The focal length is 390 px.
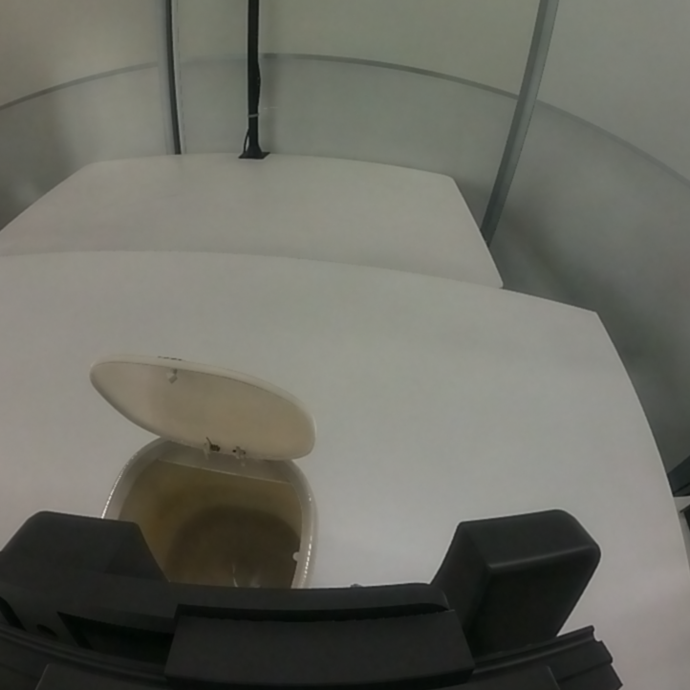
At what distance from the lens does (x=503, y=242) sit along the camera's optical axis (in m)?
1.229

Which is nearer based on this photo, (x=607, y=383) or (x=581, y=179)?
(x=607, y=383)

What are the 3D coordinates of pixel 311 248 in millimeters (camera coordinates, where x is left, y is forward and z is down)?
(58, 667, -169)

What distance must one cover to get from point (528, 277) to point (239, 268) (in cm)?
97.2

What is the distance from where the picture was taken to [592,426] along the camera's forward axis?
1.482 feet

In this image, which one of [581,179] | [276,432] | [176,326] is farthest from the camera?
[581,179]

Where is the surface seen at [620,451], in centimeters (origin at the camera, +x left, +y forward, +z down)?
(-38.1, 42.7, 13.1)

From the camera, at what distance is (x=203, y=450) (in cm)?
23.6

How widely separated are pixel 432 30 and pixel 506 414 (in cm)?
103.2

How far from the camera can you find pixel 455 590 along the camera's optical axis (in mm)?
46

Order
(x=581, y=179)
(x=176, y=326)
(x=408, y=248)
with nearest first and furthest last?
(x=176, y=326)
(x=408, y=248)
(x=581, y=179)

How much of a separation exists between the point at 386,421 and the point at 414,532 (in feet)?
0.424

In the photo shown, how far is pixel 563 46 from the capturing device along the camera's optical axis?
747 mm

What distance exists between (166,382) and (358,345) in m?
0.360

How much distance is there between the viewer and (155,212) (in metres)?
0.749

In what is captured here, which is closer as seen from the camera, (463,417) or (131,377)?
(131,377)

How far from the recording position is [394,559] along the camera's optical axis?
1.027 ft

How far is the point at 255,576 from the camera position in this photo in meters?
0.284

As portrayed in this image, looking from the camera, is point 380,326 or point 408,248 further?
point 408,248

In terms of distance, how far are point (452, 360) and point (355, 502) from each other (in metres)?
0.241

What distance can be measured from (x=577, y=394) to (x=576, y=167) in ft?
2.537

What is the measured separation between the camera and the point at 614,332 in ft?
3.126

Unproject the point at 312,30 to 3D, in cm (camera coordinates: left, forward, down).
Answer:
(6.8, 83.4, -87.7)
